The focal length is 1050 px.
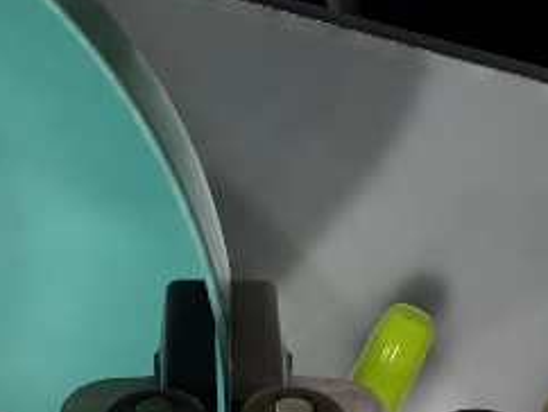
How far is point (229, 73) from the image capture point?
0.701 feet

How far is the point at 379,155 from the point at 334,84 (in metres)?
0.017

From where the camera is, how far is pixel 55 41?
184 millimetres

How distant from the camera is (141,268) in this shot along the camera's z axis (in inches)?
7.79

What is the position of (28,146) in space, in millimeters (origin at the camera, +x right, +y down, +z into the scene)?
(-48, -12, 201)

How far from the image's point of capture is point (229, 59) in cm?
21.3

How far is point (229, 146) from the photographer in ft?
0.716

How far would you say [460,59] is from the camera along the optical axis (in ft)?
0.687

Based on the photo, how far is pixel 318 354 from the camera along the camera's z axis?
0.230 metres

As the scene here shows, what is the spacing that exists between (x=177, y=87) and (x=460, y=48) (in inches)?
2.43

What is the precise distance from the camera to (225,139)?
0.218 m

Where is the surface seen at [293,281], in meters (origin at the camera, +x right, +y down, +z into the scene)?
(0.004, 0.016, 0.226)

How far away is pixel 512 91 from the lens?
0.210m

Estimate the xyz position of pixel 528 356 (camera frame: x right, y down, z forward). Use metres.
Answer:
(0.053, 0.032, 0.226)

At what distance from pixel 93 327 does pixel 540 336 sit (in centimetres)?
9.3
